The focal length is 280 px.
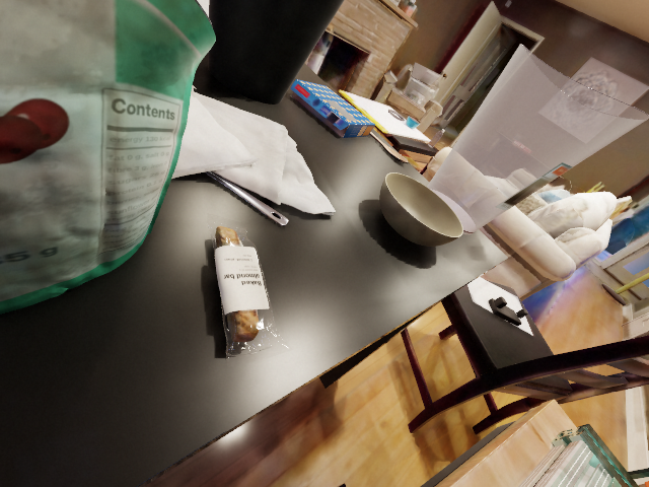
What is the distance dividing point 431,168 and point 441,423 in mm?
1555

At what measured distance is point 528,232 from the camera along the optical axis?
1.683 m

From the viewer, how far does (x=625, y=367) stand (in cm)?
73.4

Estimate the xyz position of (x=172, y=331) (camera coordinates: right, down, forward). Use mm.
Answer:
(-117, 68, 221)

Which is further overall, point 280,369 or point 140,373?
point 280,369

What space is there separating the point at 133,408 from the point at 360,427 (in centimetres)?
104.2

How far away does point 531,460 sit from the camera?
1.038 ft

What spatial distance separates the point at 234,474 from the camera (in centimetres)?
77.3

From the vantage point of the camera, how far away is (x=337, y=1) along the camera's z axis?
0.517 metres

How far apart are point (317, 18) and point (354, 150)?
267mm

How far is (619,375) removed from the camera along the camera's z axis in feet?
2.974

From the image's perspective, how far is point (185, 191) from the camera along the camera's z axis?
1.080 ft

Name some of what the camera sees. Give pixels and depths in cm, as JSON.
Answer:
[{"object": "dark wooden chair", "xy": [495, 351], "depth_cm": 93.9}, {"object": "wrapped snack", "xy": [250, 345], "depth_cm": 21.9}, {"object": "white cloth", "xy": [263, 138], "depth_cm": 46.3}, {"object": "white translucent tall bin", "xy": [535, 131], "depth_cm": 49.8}, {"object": "blue box", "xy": [338, 119], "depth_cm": 69.4}, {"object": "beige bowl", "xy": [400, 199], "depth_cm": 56.3}]

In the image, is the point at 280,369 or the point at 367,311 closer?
the point at 280,369

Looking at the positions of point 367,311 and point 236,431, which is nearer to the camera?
point 367,311

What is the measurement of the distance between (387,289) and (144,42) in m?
0.341

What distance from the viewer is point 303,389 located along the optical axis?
1.021 meters

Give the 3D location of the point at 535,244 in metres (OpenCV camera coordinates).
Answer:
(1.230, 0.003, 1.657)
